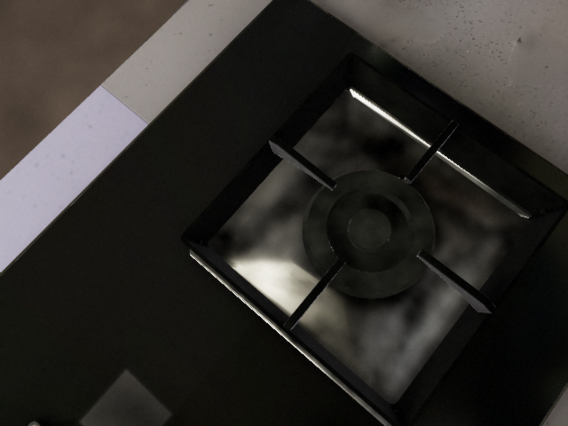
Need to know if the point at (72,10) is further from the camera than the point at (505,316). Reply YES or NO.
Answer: YES
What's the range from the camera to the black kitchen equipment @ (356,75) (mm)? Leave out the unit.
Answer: 410
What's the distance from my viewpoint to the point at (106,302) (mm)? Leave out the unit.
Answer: 407
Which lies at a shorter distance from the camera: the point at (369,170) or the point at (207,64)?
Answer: point at (369,170)
